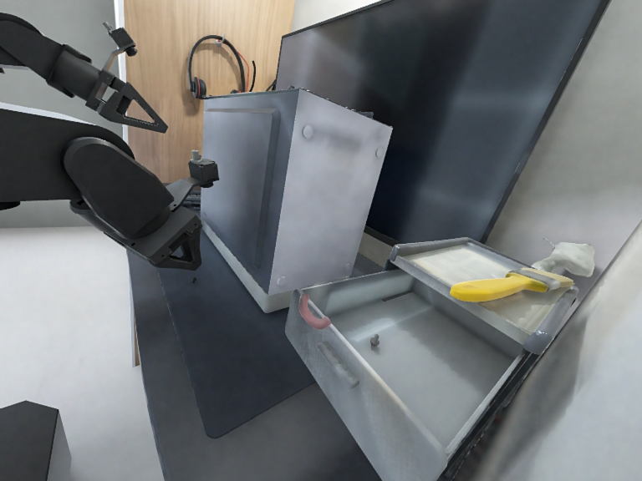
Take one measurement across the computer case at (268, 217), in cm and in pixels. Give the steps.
Physical size ≈ 28.2 cm
Endpoints: (248, 289), (305, 89)
Size in pixels = √((305 − 248)² + (289 − 89)²) = 208 px
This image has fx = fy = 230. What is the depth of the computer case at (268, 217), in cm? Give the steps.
Distance = focal length × physical size ÷ size in pixels = 230 × 28.2 ÷ 208 = 31.2 cm
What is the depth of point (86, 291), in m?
1.276
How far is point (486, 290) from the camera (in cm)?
16.0
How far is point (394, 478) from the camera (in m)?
0.106
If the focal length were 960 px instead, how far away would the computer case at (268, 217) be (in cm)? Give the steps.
Distance = focal length × physical size ÷ size in pixels = 960 × 28.2 ÷ 208 = 130.2 cm
